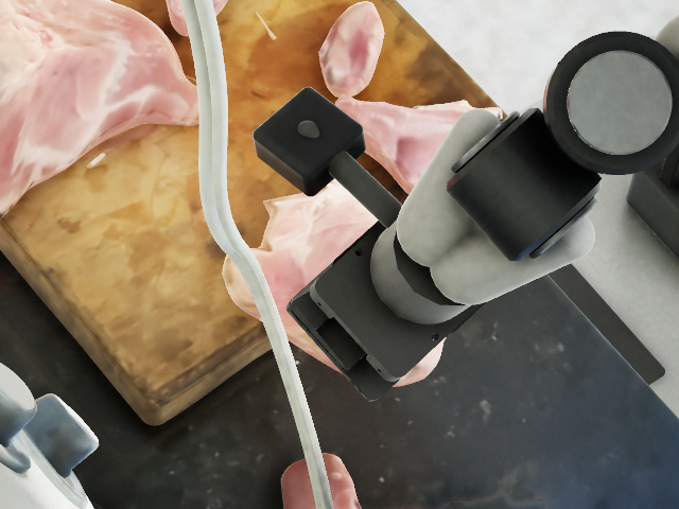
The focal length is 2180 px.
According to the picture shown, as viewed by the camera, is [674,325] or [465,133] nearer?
[465,133]

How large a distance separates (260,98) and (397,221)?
0.31 m

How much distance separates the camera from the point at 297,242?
3.976 ft

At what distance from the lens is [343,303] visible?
1.09 metres

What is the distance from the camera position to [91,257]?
1.28 m

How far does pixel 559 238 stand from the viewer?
1.00 meters

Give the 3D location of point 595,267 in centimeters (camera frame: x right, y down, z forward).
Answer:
(25.4, 1.3, 216.6)

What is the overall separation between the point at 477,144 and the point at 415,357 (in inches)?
5.47

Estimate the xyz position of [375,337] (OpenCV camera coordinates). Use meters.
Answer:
(0.018, 0.042, 1.090)

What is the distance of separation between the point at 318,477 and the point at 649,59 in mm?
236

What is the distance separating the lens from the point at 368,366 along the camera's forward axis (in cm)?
111.6

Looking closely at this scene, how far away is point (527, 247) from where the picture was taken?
1.00 meters

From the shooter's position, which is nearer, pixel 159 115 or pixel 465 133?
pixel 465 133

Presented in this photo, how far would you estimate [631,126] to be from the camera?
961 mm

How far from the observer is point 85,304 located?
4.135 feet

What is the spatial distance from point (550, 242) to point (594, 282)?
116.5cm

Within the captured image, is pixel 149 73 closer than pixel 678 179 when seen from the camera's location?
Yes
